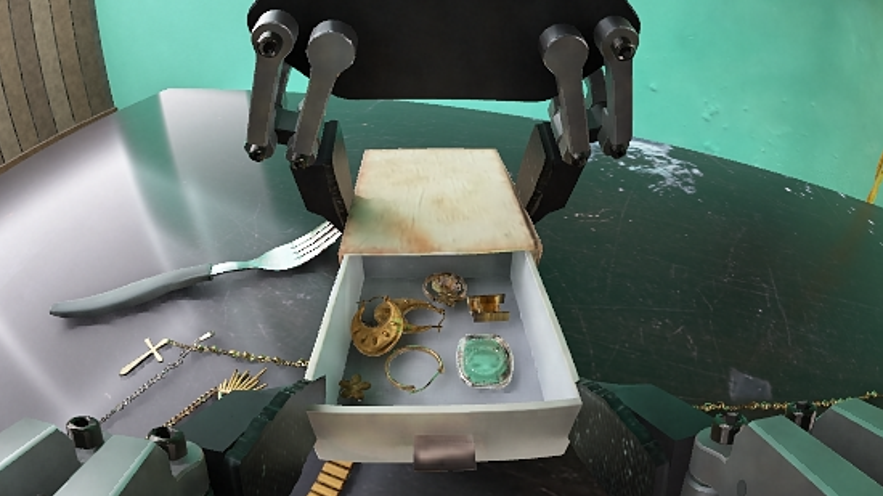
wrist view, fingers at the cream box sleeve, up or down? Up.
How much further along its pointing direction must the tool tip go to reach the level of the grey handled fork? 94 millimeters.
In order to align with the gold crescent earring seen at (360,336), should the arm translate left or right? Left.
How far to the left or right of where the gripper is pointing is the grey handled fork? Left by 85 millimeters.
Which side of the fingers is the cream box sleeve on, and how far over? Left by 6 millimeters.
